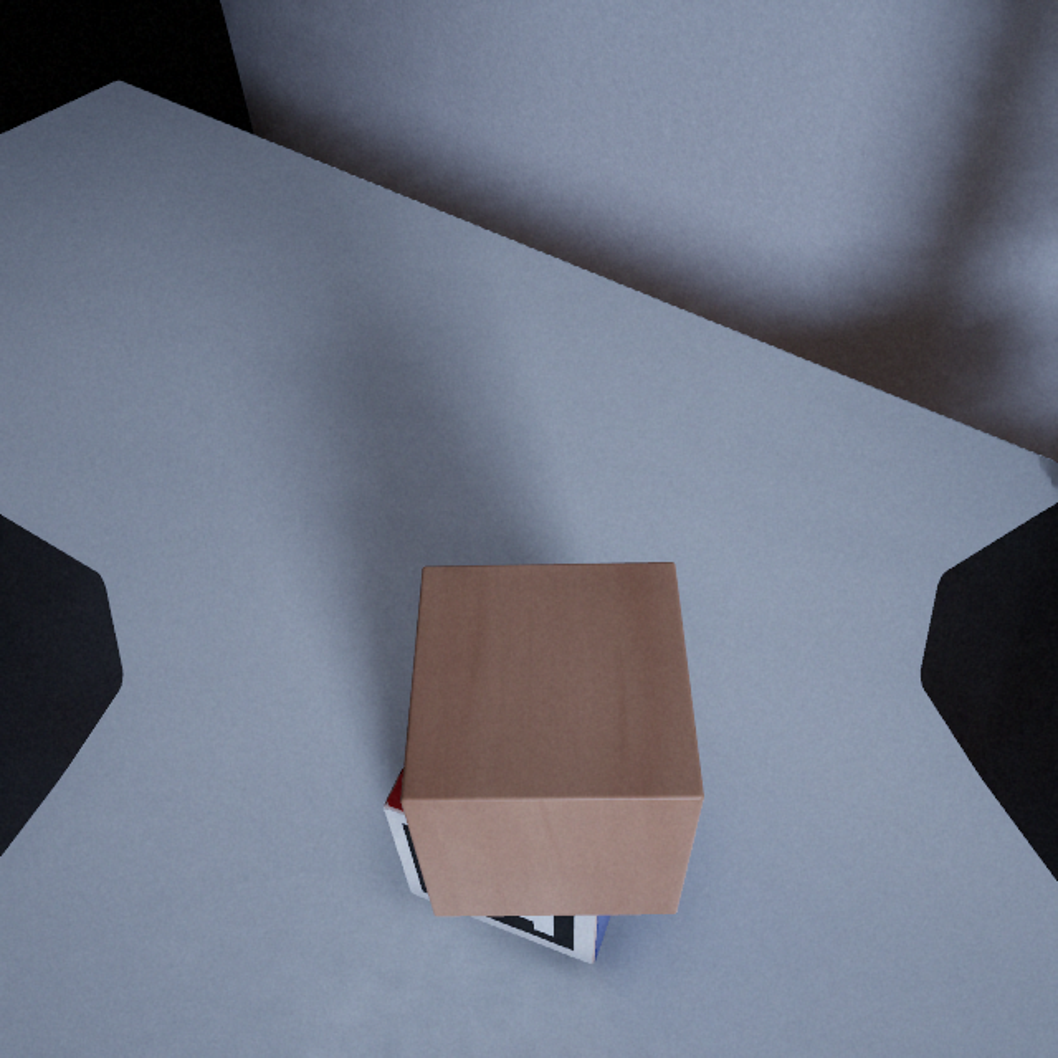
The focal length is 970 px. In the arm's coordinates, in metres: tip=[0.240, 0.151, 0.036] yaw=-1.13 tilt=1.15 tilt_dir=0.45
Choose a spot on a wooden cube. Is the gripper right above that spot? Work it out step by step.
Wooden cube: at (552, 723)
Where the gripper would land: (545, 1011)
Gap right in the picture ≈ 0.003 m
Gap up in the picture ≈ 0.013 m
Picture right, in the arm's axes = (cos(yaw), sin(yaw)) = (cos(-1.13), sin(-1.13)) = (0.427, -0.904)
Picture up, in the arm's axes = (-sin(yaw), cos(yaw)) = (0.904, 0.427)
Move = gap right × picture right + gap up × picture up = 0.003 × (0.427, -0.904) + 0.013 × (0.904, 0.427) = (0.013, 0.003) m
New position = tip + move = (0.240, 0.151) + (0.013, 0.003) = (0.253, 0.154) m
Length of the move = √(0.013² + 0.003²) = 0.013 m
Lined up (within 0.02 m)? 0.013 < 0.02, so yes
